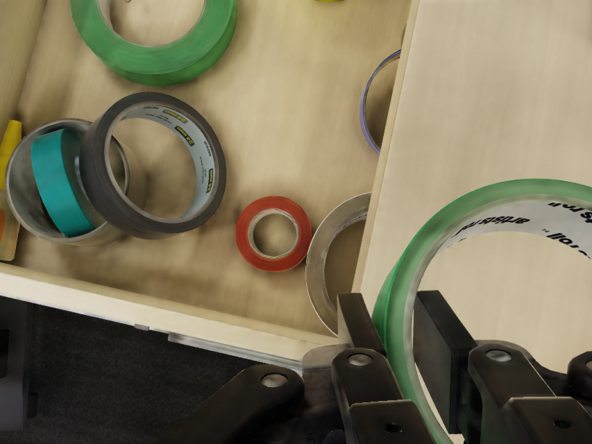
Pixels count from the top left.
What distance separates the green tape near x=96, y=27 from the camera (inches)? 16.5 inches
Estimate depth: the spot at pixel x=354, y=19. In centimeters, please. 44.8 centimeters
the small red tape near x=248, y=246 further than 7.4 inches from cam yes
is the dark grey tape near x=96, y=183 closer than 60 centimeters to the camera yes
